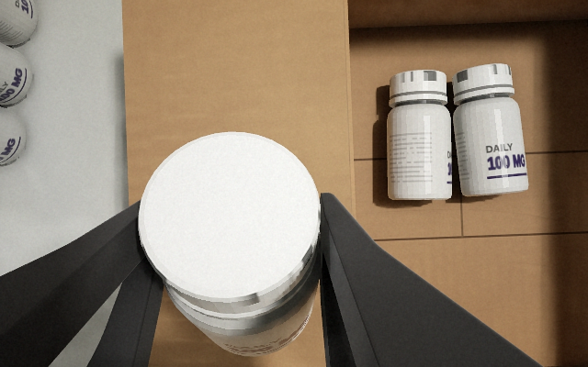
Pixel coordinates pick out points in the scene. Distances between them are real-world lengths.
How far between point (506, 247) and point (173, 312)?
0.23 metres

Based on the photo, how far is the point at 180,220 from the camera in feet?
0.29

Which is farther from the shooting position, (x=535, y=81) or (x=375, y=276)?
(x=535, y=81)

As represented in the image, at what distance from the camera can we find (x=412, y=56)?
32.1cm

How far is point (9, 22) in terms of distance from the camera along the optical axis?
0.30m

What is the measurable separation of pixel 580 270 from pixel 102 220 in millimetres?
323

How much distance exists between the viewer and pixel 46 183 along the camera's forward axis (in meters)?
0.33

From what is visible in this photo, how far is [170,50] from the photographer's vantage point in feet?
0.65

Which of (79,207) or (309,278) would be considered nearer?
(309,278)

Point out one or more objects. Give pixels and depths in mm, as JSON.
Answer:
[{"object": "white jar", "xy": [482, 151], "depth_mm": 284}]

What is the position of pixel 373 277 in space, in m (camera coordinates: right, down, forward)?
(0.012, 0.014, 0.070)

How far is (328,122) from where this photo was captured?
174 millimetres

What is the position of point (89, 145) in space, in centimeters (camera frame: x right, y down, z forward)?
(-13.9, -2.6, 32.5)

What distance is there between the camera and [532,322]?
0.32 m

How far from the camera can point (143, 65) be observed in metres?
0.20

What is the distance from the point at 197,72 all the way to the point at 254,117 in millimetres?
31

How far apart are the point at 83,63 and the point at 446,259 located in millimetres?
279

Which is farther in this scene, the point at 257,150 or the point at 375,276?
the point at 257,150
